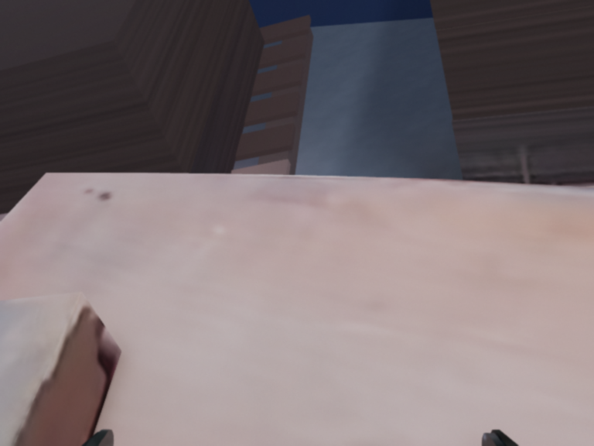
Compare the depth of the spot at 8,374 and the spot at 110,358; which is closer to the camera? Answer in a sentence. That's the spot at 8,374.
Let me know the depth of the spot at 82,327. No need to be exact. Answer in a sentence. The depth is 14 in.
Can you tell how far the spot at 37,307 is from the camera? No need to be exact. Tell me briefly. Somewhere near 14 in.
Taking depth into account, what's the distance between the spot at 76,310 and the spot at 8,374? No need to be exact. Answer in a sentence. They're about 2 in apart.
